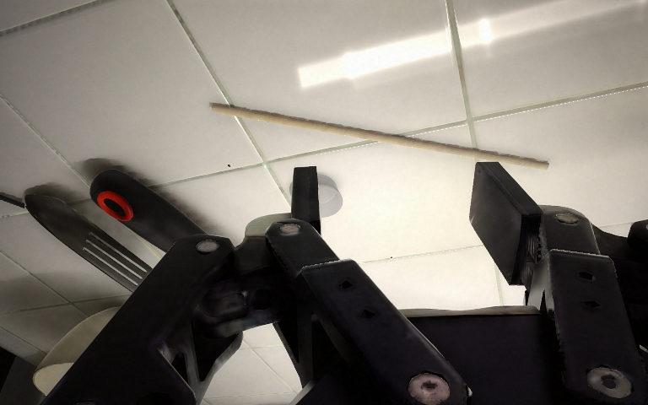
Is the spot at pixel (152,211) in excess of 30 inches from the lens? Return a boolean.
False

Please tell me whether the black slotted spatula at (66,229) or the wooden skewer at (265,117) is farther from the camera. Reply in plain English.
Of the black slotted spatula at (66,229) and the wooden skewer at (265,117), the one with the larger depth is the black slotted spatula.

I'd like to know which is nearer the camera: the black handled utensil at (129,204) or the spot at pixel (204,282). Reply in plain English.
The nearer to the camera, of the black handled utensil at (129,204) and the spot at pixel (204,282), is the spot at pixel (204,282).

